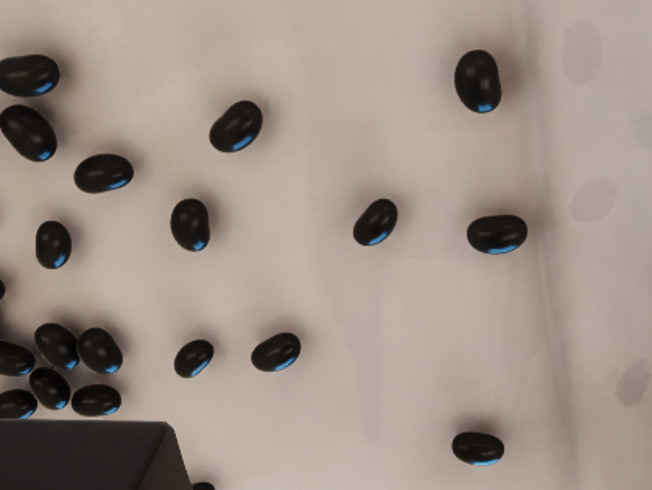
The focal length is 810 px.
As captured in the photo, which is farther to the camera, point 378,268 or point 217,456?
point 217,456

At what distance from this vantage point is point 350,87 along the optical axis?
0.413 feet

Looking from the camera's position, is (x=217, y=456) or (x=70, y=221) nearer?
(x=70, y=221)

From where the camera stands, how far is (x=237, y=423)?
167 mm

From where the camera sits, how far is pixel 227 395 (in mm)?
163

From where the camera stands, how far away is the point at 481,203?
0.133m

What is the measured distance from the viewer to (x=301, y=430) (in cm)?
16.5

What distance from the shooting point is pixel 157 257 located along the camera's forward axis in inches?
5.81

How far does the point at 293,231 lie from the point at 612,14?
67 millimetres

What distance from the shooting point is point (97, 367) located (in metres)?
0.155

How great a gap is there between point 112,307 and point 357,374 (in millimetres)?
47

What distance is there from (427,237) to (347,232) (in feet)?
0.045

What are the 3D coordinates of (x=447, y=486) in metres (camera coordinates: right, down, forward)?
(0.025, 0.050, 0.169)

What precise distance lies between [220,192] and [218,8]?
3.1 cm

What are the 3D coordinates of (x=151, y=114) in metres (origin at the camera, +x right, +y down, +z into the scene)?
(-0.028, -0.021, 0.133)

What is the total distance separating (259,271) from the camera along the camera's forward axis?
0.147 metres

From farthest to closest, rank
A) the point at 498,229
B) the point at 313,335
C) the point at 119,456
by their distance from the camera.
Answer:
the point at 313,335 > the point at 498,229 > the point at 119,456
